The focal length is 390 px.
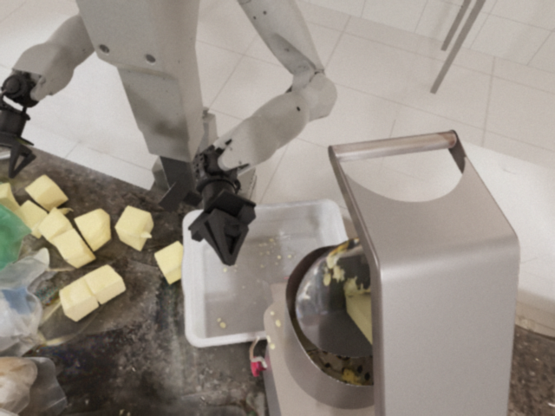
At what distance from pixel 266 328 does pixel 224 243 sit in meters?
0.181

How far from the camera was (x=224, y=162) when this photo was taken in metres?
0.690

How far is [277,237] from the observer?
1.154 m

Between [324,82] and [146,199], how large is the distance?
63.5 cm

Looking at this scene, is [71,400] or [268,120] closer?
[268,120]

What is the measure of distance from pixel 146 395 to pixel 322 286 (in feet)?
2.258

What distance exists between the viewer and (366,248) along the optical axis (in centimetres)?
30.5

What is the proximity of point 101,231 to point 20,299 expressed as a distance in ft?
0.844

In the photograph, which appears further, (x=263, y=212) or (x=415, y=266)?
(x=263, y=212)

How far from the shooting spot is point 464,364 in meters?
0.325

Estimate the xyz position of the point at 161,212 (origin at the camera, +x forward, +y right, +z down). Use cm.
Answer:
(118.2, -35.0, 1.4)

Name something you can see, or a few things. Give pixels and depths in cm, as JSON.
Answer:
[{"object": "grey metal machine", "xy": [416, 315], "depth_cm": 30.3}, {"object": "yellow butter block", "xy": [133, 229], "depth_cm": 105.4}]

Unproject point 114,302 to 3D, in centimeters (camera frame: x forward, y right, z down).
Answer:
(103.7, -43.4, 25.0)

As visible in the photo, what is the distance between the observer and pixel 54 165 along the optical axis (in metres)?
1.245

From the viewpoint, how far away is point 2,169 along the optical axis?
1224mm

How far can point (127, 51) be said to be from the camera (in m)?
0.962

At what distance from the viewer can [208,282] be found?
3.525ft

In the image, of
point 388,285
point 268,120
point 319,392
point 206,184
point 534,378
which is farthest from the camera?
point 534,378
